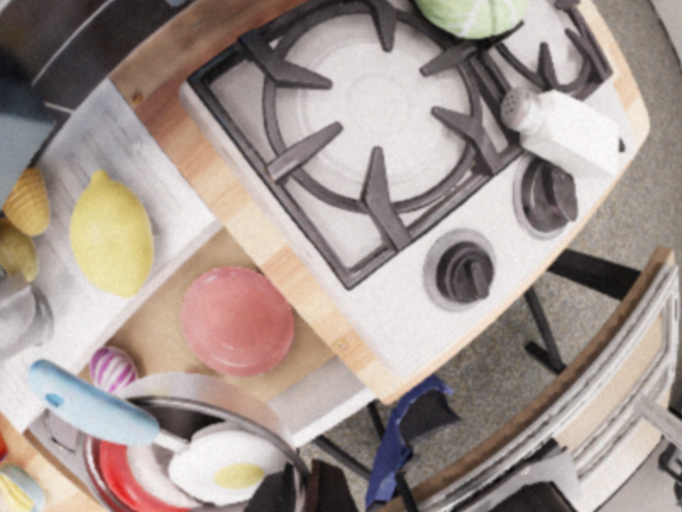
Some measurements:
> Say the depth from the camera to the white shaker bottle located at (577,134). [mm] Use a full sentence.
The estimated depth of the white shaker bottle located at (577,134) from the camera is 124 mm.
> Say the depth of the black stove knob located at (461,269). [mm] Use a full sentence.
The estimated depth of the black stove knob located at (461,269) from the camera is 156 mm.
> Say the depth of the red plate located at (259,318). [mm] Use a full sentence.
The estimated depth of the red plate located at (259,318) from the camera is 253 mm.
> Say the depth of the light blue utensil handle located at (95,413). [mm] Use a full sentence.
The estimated depth of the light blue utensil handle located at (95,413) from the camera is 55 mm.
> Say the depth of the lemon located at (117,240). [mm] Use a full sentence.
The estimated depth of the lemon located at (117,240) from the camera is 114 mm.
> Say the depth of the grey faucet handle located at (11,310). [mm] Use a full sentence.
The estimated depth of the grey faucet handle located at (11,310) from the camera is 97 mm.
